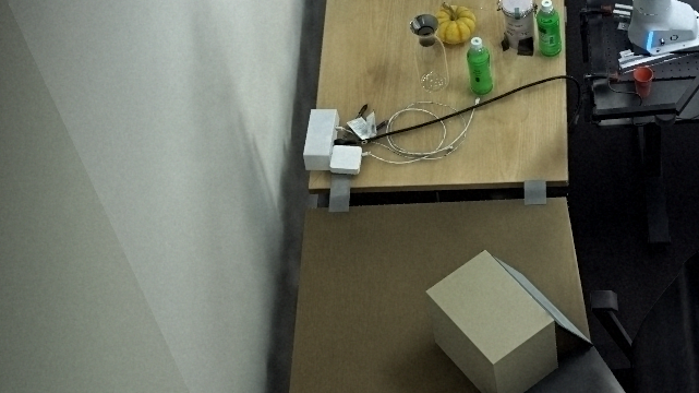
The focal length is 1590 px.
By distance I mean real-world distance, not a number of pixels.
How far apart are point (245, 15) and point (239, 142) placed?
36.8cm

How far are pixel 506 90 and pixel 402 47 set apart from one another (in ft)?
1.182

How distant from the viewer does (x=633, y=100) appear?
4621 millimetres

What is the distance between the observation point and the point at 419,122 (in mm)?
4569

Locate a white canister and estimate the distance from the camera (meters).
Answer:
[514, 35], 4.626 meters

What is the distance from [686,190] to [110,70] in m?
2.772

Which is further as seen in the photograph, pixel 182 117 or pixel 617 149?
pixel 617 149

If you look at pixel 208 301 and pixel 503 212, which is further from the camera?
pixel 503 212

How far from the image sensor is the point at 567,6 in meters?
5.838

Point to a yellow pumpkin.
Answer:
[450, 27]

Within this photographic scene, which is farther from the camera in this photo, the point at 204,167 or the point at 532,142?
the point at 532,142

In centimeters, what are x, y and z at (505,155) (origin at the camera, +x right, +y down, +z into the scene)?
(43.9, -11.5, 445.6)

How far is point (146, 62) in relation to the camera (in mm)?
3266

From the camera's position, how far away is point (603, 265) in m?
5.161

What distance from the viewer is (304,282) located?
4.306m

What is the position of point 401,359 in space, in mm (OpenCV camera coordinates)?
(136, 423, 4121)

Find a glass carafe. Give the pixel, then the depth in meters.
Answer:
(428, 63), 4.508 meters

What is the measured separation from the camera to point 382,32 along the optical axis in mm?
4793

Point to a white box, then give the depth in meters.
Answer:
(320, 161), 4.494 meters

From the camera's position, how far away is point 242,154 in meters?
4.131

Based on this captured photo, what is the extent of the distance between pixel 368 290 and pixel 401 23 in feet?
3.131

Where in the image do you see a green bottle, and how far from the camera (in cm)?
(482, 76), 451.9 cm
